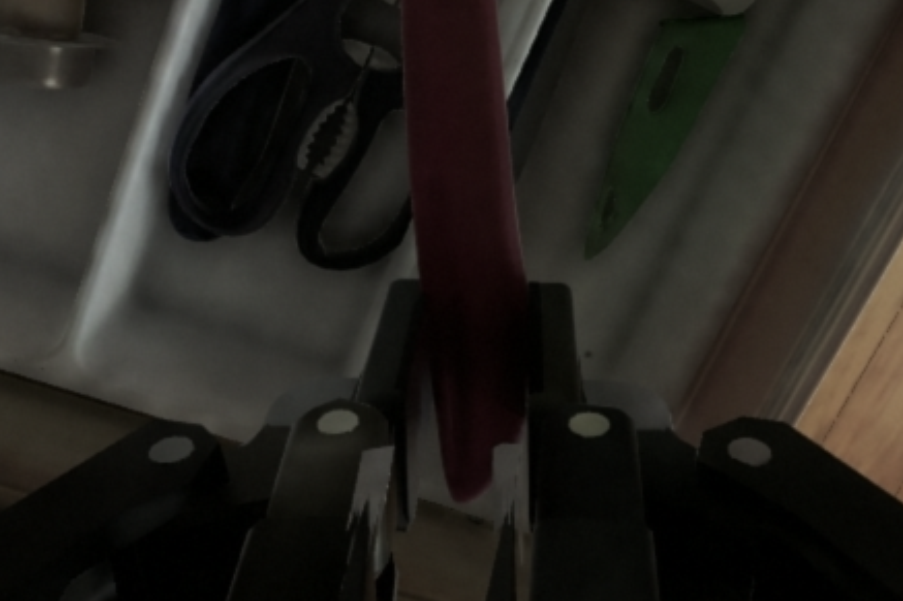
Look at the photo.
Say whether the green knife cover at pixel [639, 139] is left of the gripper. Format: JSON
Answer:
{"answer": false}
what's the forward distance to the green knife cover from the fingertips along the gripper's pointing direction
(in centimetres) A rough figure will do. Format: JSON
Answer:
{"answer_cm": 18}
